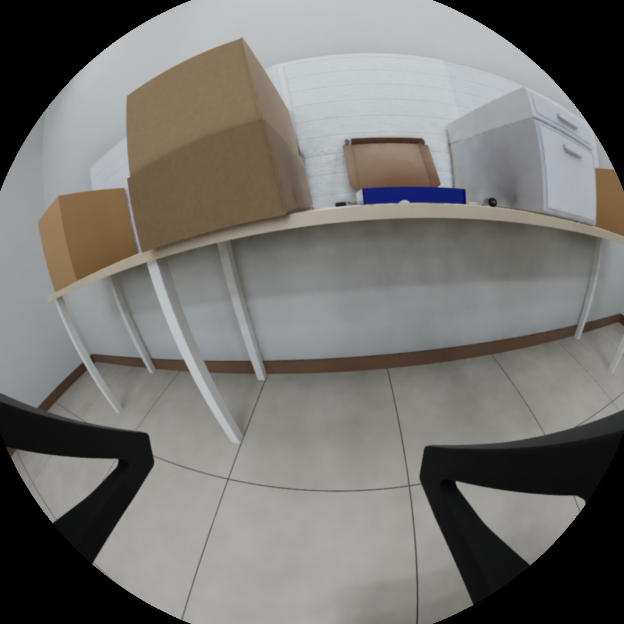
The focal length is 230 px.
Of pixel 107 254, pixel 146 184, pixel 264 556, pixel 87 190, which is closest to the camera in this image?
pixel 146 184

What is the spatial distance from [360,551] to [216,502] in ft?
1.552

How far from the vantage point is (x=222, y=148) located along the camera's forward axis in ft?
0.979

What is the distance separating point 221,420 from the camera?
2.299 ft

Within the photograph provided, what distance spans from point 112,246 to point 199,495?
1.076 metres

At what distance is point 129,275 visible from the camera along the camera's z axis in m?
0.992

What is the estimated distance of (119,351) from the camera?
1.296 m

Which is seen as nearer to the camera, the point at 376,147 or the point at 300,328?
the point at 376,147

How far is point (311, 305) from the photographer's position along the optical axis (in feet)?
3.143

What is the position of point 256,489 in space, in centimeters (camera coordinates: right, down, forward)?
(-18.2, 58.1, 58.3)

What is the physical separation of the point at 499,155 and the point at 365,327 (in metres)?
0.826

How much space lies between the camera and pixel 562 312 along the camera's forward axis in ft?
2.590

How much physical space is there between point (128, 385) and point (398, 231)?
1740 mm

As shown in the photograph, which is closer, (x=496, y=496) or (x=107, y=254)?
(x=496, y=496)

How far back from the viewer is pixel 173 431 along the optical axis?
0.812m

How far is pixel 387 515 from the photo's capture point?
45.3 cm

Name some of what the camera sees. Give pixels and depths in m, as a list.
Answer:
- brown cardboard box (208, 190): 0.332 m

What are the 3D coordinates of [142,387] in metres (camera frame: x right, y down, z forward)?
(-1.050, 0.466, 1.105)
